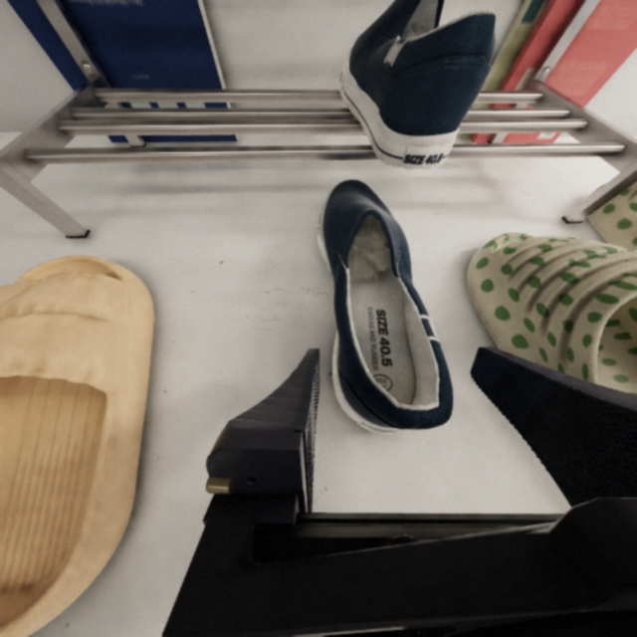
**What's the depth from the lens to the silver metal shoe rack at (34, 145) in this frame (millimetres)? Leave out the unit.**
189

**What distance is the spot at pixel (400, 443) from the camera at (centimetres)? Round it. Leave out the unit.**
15

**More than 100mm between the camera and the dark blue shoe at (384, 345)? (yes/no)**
yes

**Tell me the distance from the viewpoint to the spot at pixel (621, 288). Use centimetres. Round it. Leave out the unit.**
13

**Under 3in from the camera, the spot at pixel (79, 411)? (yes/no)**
no

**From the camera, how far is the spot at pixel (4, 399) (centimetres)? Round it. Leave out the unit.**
14

